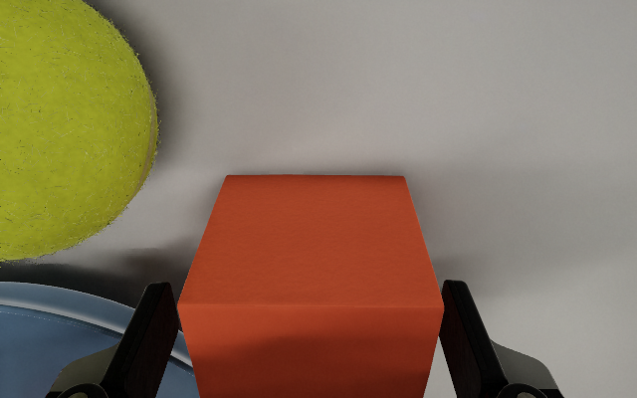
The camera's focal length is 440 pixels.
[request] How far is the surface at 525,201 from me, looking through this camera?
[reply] 0.157 m.
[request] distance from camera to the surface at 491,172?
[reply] 0.150 m.
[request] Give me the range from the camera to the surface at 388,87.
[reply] 0.134 m.
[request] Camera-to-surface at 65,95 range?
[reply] 0.084 m.
